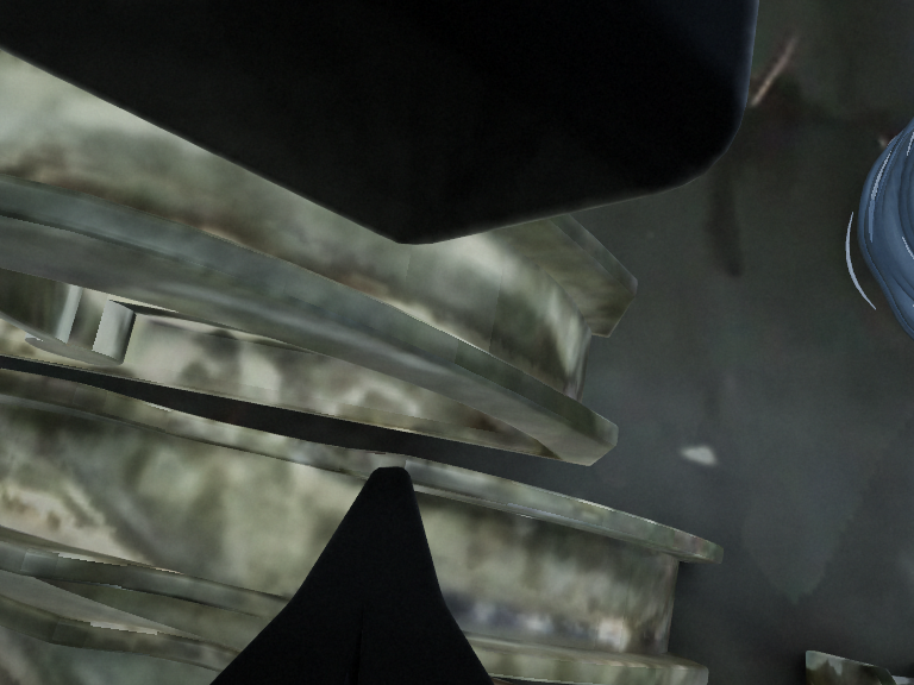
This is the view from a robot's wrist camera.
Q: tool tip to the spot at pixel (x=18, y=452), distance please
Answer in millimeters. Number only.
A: 82
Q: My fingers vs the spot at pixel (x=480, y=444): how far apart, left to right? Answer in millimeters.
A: 14 to the right
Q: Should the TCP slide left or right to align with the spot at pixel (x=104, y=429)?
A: left
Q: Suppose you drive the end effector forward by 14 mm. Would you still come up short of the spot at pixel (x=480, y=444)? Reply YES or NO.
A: YES
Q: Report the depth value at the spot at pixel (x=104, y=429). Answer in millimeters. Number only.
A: 153
